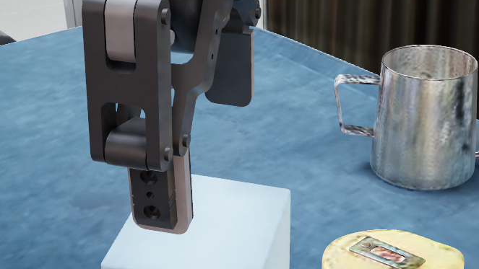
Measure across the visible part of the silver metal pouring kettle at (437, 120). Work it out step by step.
Actual size ≈ 9.8 cm
Opposite edges: (427, 190), (448, 47)
Apparent size = √((448 - 427)² + (190 - 47)²) = 145 px
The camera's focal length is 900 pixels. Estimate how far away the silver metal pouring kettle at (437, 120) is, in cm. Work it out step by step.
Depth = focal length · actual size / apparent size = 900 · 9.8 / 145 = 60.8 cm
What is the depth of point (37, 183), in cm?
58.9
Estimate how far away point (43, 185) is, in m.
0.586
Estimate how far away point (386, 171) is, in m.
0.583
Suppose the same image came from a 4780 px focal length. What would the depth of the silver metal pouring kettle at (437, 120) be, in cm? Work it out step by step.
Depth = focal length · actual size / apparent size = 4780 · 9.8 / 145 = 323.1 cm
